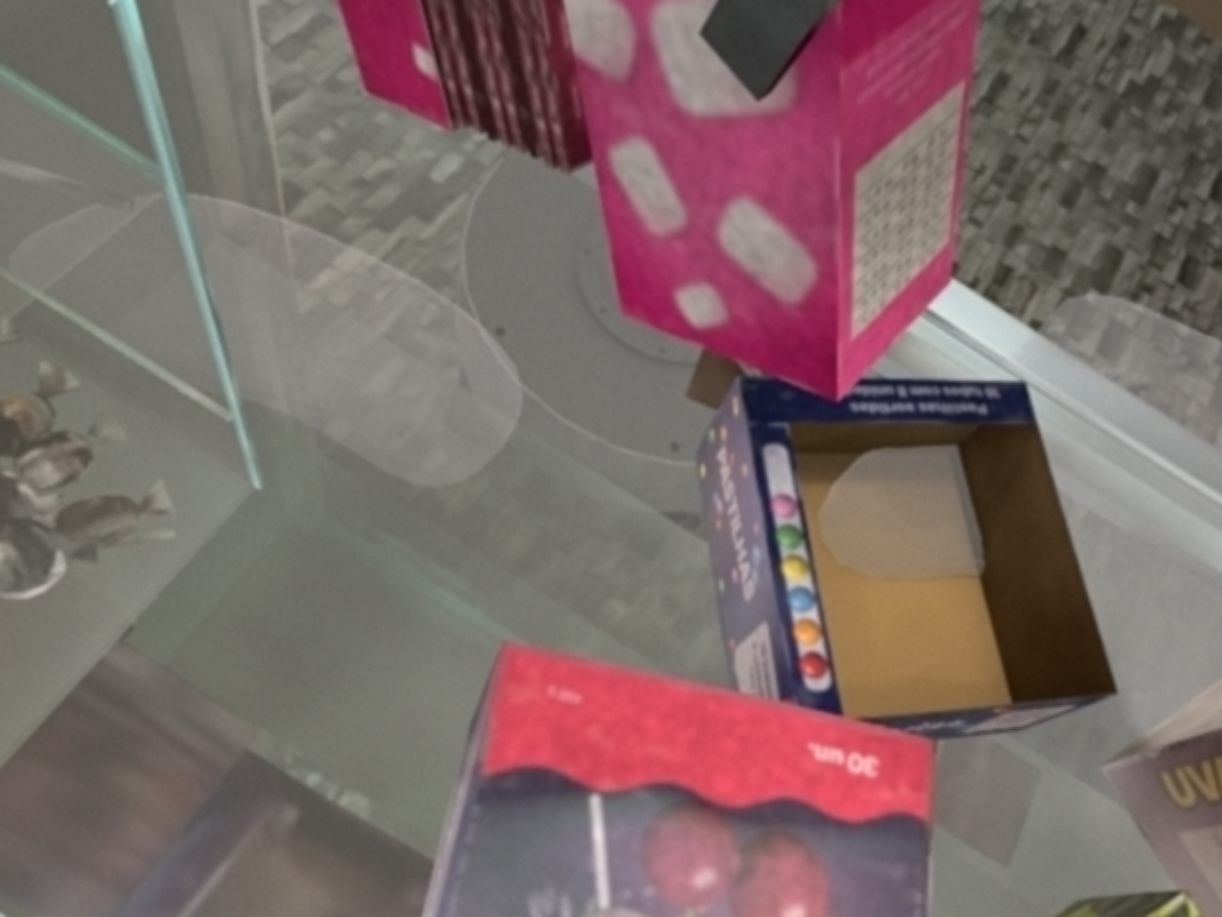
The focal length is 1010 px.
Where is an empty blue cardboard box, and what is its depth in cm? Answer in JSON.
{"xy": [756, 446], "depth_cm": 34.5}
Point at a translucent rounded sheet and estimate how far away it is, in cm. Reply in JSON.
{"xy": [275, 279], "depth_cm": 37.5}
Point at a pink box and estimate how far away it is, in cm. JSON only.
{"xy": [373, 18], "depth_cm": 33.7}
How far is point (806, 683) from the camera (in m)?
0.32
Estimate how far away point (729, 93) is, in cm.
19.6
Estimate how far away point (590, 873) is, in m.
0.23
